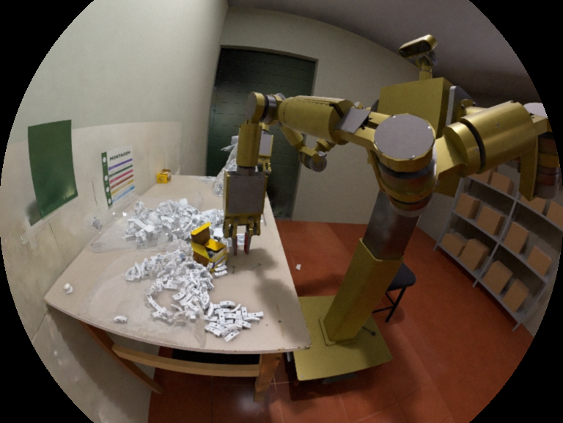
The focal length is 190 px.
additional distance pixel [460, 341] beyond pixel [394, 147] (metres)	0.71
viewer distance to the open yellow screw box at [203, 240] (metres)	0.44
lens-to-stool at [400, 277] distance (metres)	1.02
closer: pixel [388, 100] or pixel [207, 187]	pixel [388, 100]
